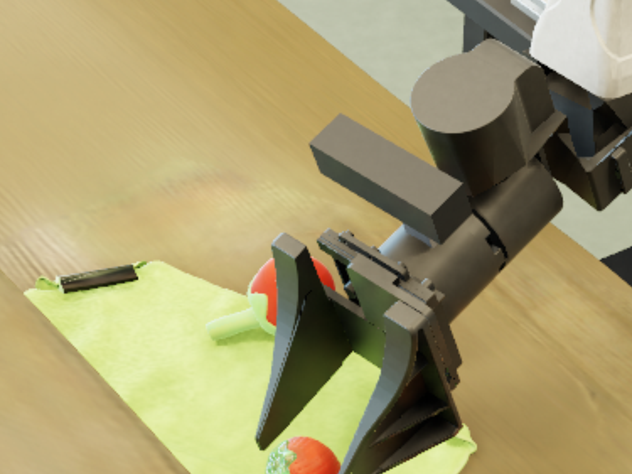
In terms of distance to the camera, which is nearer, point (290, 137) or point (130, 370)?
point (130, 370)

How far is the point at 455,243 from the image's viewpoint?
144.2 cm

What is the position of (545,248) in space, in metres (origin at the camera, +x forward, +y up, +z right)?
(1.667, -0.007, 0.143)

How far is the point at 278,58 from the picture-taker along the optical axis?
6.037ft

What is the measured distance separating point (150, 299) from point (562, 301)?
0.821 feet

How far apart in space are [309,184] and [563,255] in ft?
0.575

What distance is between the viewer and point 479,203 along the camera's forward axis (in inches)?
57.13

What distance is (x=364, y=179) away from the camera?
4.564ft

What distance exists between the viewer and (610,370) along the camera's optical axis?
5.156 ft

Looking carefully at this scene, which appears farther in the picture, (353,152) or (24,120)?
(24,120)

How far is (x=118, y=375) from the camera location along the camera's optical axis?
1560 millimetres

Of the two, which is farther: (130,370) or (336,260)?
(130,370)

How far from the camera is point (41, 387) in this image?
1.356 meters

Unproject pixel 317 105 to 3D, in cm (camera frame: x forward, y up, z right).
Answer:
(179.3, 8.8, 0.1)

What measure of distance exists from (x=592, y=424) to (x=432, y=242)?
172mm

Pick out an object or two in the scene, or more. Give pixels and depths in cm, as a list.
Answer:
- red strawberry [307, 463]: 144.3 cm

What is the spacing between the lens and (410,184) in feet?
4.517

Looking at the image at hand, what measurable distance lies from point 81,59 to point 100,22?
0.049m
